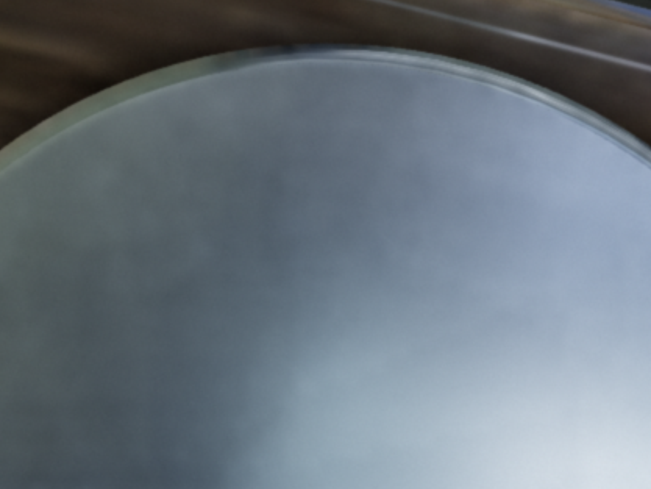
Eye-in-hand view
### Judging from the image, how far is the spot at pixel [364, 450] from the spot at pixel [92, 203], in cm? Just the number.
2.7

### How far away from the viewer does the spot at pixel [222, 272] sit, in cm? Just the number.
6.5

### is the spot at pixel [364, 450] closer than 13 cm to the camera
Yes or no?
Yes.

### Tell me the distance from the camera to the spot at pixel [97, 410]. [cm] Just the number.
6.5

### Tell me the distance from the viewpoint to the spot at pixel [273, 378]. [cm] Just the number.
6.5

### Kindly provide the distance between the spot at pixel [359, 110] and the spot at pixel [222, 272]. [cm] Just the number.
1.5

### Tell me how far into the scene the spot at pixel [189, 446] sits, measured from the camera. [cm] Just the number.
6.6

